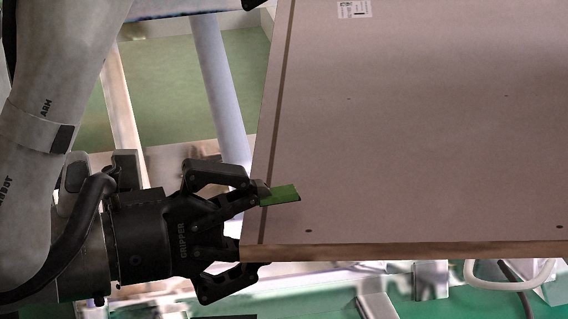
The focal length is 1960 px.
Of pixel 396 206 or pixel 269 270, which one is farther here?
pixel 269 270

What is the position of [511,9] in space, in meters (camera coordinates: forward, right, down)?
(2.287, 0.265, -0.176)

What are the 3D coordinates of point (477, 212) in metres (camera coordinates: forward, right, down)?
(1.795, 0.177, 0.048)

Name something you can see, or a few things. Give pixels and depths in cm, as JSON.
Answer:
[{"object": "pedal cable", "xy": [527, 307], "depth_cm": 359.1}]

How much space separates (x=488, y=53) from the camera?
7.087 feet

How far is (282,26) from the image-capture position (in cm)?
226.5

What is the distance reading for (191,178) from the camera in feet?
5.737

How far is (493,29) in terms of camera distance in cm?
222.7

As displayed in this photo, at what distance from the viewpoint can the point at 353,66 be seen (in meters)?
2.142

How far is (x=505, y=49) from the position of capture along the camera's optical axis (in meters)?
2.169

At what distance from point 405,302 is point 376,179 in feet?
5.978

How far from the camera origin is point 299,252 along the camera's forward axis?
175.4cm

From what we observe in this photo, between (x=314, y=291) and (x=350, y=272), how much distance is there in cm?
8.2

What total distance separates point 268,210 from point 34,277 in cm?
24.1

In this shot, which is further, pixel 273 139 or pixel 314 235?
pixel 273 139

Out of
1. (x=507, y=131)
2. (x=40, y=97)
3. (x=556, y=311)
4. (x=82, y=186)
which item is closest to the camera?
(x=40, y=97)

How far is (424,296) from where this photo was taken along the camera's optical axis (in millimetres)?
3665

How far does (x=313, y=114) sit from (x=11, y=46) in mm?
499
